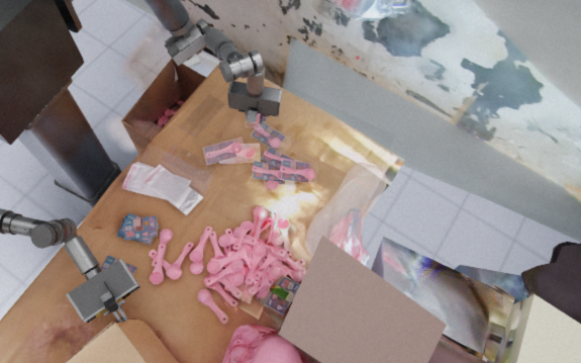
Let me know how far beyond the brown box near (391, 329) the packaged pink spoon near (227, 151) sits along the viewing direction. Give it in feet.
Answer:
Approx. 1.4 feet.
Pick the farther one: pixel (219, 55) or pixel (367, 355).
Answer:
Pixel (219, 55).
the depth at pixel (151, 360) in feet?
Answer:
Approx. 3.9 feet.
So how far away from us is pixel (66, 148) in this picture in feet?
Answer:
Approx. 4.4 feet.
